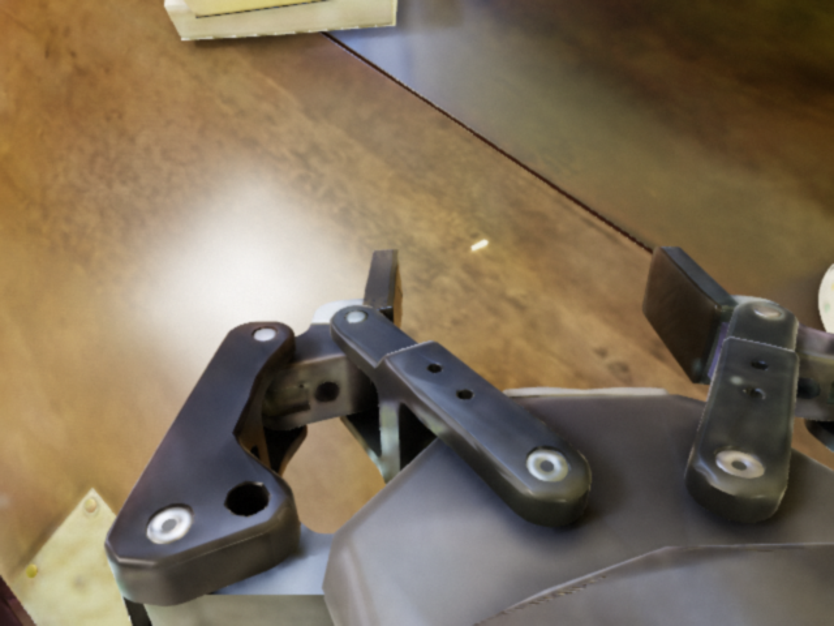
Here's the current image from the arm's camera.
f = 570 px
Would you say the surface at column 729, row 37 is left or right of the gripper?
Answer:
right
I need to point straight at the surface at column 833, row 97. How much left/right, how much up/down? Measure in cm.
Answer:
16.6 to the right; 3.3 up
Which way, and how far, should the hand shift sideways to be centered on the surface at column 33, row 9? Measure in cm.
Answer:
28.2 to the left
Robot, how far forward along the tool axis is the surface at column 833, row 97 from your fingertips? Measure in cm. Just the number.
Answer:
12.7
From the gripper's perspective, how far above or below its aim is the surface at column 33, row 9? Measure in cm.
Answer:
6.8 up
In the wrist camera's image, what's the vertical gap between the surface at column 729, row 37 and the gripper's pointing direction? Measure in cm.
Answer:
5.7 up
